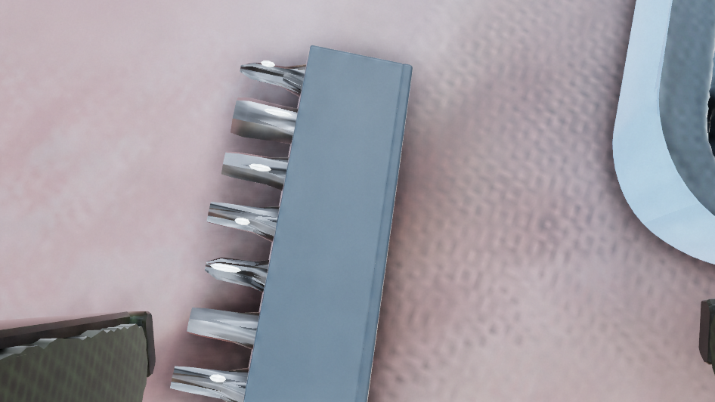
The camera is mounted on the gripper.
How far must the end effector travel sideways and vertically to aim directly at point column 194, row 373? Answer: Left: 3.1 centimeters, down: 2.3 centimeters.
What's the distance between the gripper's fingertips and point column 438, row 360? Answer: 5.7 centimeters.
Would moving the gripper 8 centimeters in its pointing direction leave it still before point column 194, row 373? Write 1 for yes and 0 for no. Answer: 0
